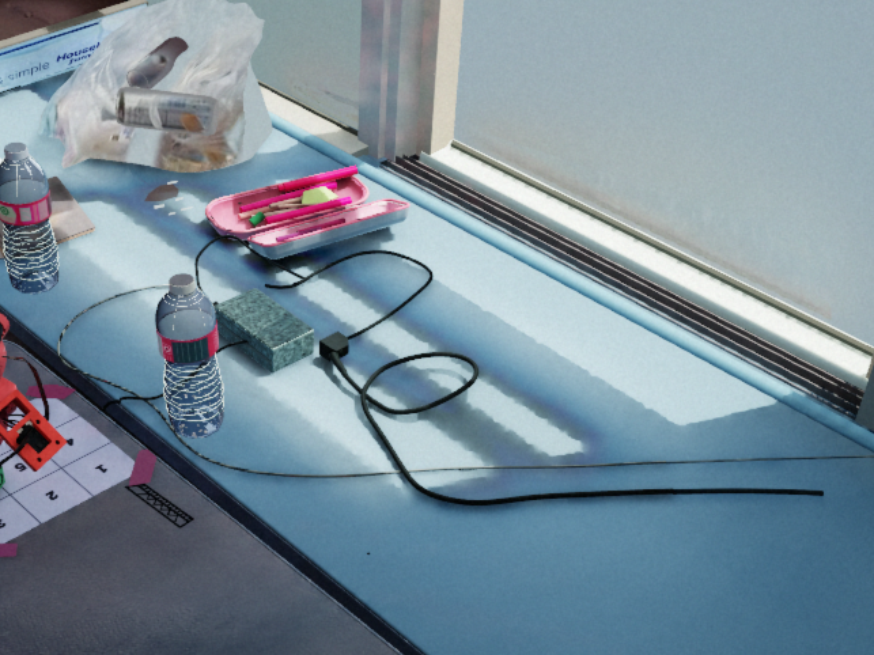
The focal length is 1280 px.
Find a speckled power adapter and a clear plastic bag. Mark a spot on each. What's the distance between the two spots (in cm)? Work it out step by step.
Speckled power adapter: pixel (276, 337), depth ≈ 155.4 cm
Clear plastic bag: pixel (78, 101), depth ≈ 196.1 cm
Offset in the image plane ≈ 51.5 cm
Depth offset = 196.1 - 155.4 = 40.7 cm
Total distance = √(offset in the image plane² + depth offset²) = √(51.5² + 40.7²) = 65.6 cm
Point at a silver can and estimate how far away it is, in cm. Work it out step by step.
Position in the image: (170, 109)
Edge pixels: (115, 105), (218, 117)
Size in the image = √((218 - 115)² + (117 - 105)²) = 104 px
Physical size ≈ 15.1 cm
Distance = focal length × physical size / size in the image = 1280 × 15.1 / 104 = 185.8 cm
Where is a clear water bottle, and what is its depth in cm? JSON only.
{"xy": [182, 383], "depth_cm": 140.3}
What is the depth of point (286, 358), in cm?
156.2
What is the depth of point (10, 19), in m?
2.135
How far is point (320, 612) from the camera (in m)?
1.210
